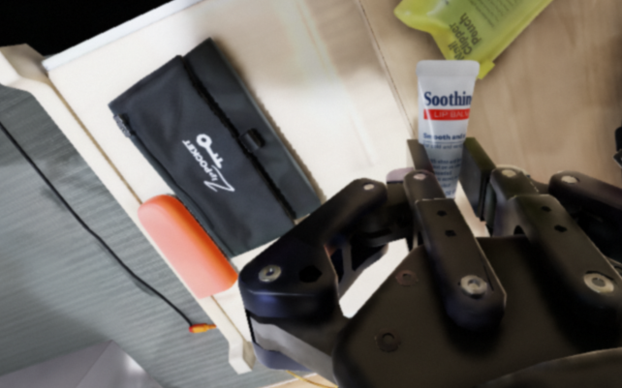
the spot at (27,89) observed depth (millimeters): 318
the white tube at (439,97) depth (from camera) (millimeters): 142
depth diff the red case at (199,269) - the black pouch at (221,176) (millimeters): 58
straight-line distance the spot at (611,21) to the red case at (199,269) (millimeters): 379
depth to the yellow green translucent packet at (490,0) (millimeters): 149
